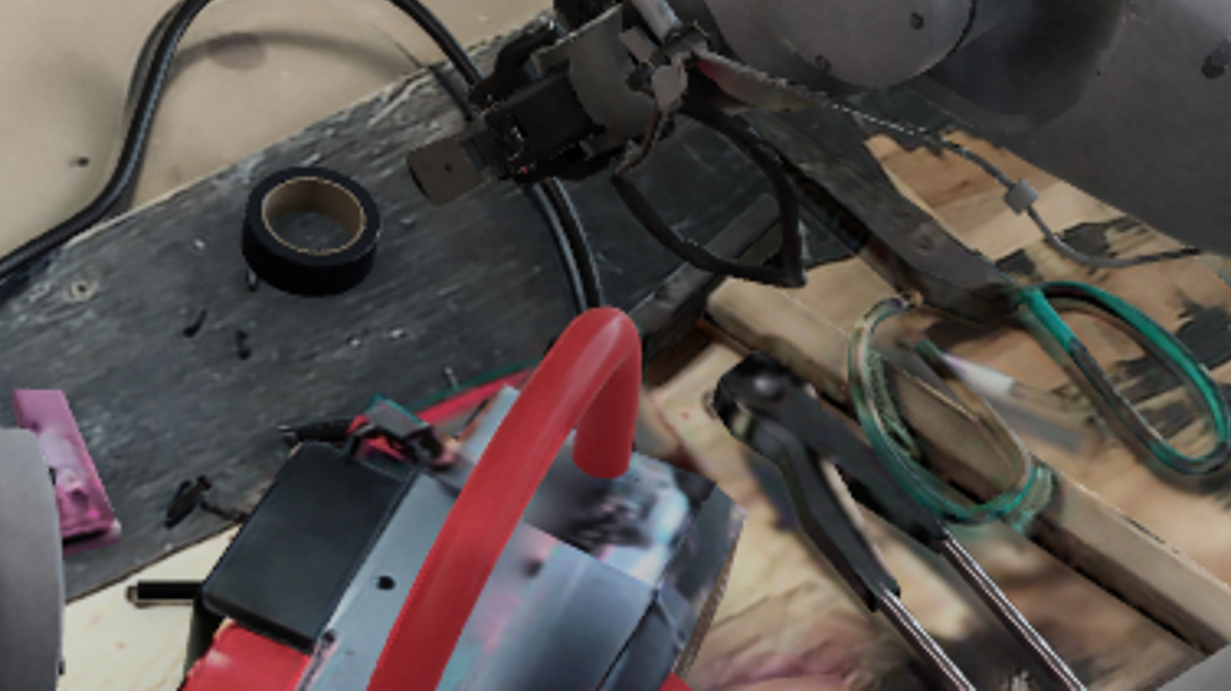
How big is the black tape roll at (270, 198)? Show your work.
Real span ≈ 4.8 cm
Edges: (242, 232), (378, 232)
Span in pixels = 378 - 242 = 136 px
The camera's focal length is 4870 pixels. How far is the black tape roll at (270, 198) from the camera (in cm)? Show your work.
Distance = focal length * real span / span in pixels = 4870 * 4.8 / 136 = 171.9 cm
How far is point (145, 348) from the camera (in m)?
1.678
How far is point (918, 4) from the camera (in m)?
1.382
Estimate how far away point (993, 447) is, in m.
1.679
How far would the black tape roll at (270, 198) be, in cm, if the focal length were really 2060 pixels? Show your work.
Distance = focal length * real span / span in pixels = 2060 * 4.8 / 136 = 72.7 cm
